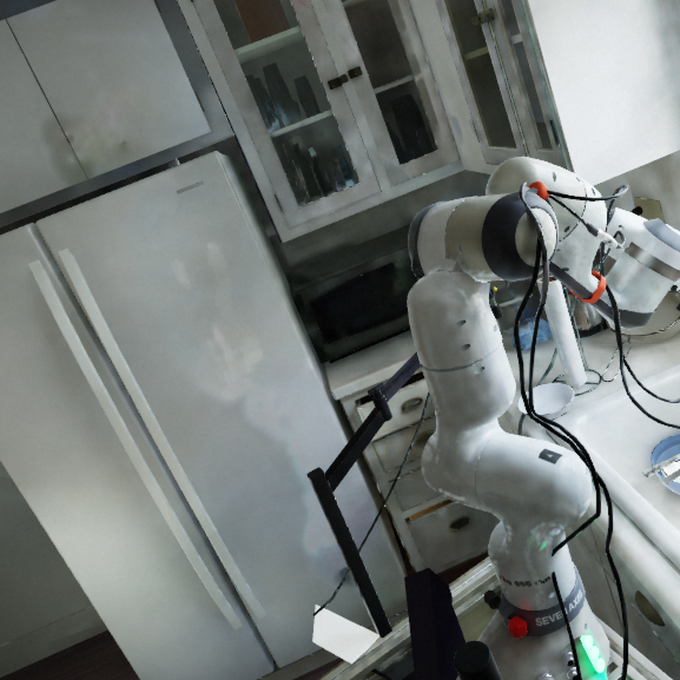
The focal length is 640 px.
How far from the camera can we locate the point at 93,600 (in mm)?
2059

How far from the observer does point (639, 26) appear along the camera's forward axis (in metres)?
1.30

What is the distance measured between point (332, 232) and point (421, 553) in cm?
125.8

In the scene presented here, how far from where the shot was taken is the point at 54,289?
175.2 cm

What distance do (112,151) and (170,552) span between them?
4.170ft

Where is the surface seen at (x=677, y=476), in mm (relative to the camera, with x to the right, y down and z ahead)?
(709, 288, 1322)

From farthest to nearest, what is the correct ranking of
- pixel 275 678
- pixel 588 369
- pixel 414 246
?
pixel 275 678 > pixel 588 369 > pixel 414 246

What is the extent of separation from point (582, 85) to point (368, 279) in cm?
104.9

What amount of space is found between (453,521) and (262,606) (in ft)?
2.31

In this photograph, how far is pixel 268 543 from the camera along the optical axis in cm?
207.6

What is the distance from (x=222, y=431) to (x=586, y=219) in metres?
1.36

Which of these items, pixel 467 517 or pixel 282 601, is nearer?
pixel 282 601

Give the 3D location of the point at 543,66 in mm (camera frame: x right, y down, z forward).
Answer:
(438, -587, 1313)

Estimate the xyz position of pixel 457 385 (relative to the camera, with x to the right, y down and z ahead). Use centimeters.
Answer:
(14.6, 5.6, 78.5)

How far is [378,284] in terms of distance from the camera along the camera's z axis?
7.318 feet

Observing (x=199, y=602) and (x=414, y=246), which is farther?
(x=199, y=602)

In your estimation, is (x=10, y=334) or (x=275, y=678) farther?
(x=275, y=678)

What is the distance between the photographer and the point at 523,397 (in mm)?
783

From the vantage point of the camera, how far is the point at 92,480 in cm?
193.6

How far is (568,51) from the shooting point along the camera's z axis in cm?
130.0

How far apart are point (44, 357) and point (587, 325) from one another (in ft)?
4.88

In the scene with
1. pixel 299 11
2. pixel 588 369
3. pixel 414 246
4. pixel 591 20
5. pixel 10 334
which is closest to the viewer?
pixel 414 246

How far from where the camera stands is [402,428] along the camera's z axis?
2188mm
